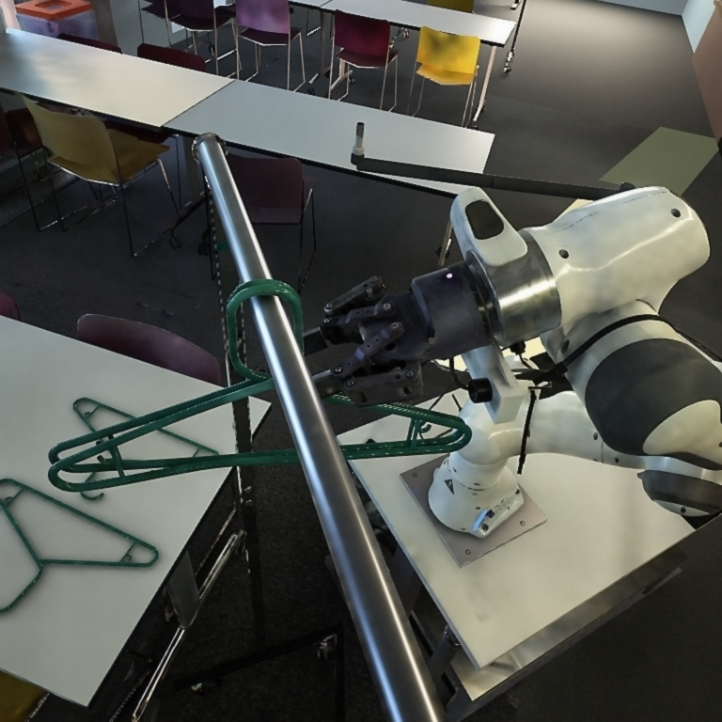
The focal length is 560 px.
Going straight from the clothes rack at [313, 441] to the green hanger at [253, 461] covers 264 millimetres.
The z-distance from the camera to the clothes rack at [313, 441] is 332 millimetres.
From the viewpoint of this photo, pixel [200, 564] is 1885 millimetres away.
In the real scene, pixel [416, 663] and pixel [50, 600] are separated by 1081 millimetres, point to point.
